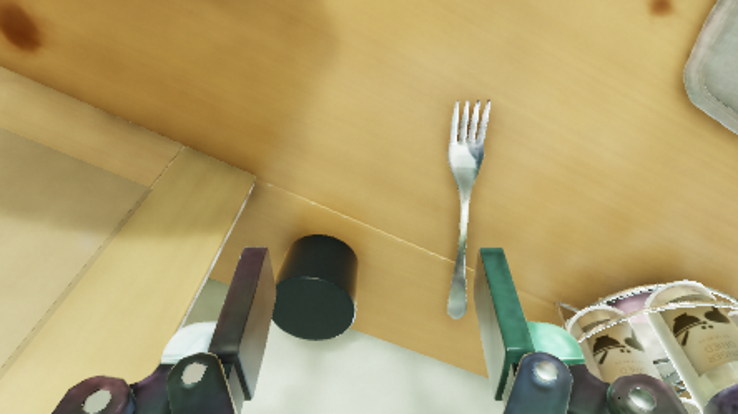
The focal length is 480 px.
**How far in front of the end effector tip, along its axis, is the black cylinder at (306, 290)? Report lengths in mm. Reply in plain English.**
The forward offset of the black cylinder at (306, 290) from the gripper's fingertips along the tool axis is 91 millimeters.

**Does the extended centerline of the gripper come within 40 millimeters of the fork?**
no

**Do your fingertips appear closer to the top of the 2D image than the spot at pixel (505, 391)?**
Yes.

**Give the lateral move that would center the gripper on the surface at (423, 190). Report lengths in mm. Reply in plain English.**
The TCP must translate sideways to align with the surface at (423, 190), by 27 millimeters right.

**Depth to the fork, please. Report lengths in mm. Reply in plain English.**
Looking through the camera, the fork is about 286 millimeters away.

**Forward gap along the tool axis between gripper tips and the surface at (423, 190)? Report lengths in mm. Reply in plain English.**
The approach depth from the fingertips to the surface at (423, 190) is about 135 millimeters.

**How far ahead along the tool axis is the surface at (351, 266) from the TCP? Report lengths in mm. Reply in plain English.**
Looking down the gripper's axis, the fingertips are behind the surface at (351, 266) by 117 millimeters.

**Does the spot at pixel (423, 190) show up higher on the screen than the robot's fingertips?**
Yes.

